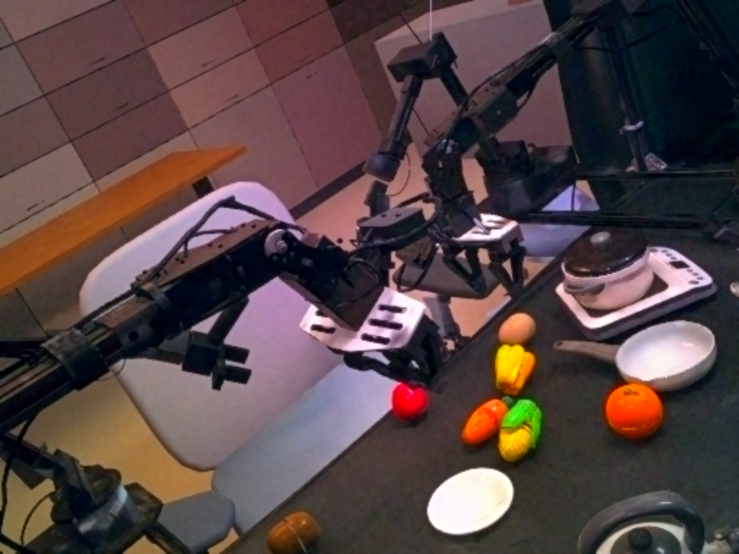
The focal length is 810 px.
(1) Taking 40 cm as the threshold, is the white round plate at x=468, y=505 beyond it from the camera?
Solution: yes
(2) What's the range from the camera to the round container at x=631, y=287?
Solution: 105.5 cm
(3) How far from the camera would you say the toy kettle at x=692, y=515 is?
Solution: 63.9 cm
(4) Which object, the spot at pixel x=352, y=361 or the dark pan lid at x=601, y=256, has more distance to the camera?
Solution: the dark pan lid at x=601, y=256
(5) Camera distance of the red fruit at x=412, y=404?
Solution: 106.9 cm
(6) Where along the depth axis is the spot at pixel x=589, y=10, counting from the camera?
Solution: 98.4 cm
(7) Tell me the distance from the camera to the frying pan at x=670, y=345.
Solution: 100.6 cm
